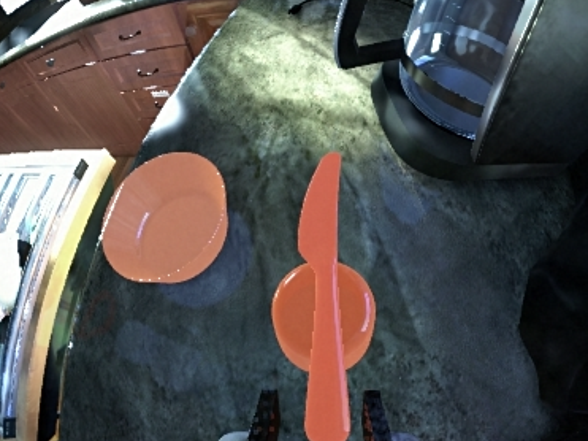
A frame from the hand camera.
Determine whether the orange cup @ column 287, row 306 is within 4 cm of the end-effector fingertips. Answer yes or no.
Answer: no
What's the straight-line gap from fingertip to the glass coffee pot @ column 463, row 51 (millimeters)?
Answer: 258 mm
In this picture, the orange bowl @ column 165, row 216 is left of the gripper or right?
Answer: left
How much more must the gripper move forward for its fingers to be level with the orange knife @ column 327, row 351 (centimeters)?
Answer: 2.0 cm
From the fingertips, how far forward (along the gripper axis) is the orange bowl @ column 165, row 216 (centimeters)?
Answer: 16.5 cm
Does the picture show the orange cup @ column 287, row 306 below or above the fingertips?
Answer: above
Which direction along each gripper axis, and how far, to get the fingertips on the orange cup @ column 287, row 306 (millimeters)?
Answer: left by 18 mm; up by 33 mm; forward by 40 mm
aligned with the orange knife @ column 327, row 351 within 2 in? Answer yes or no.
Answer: yes
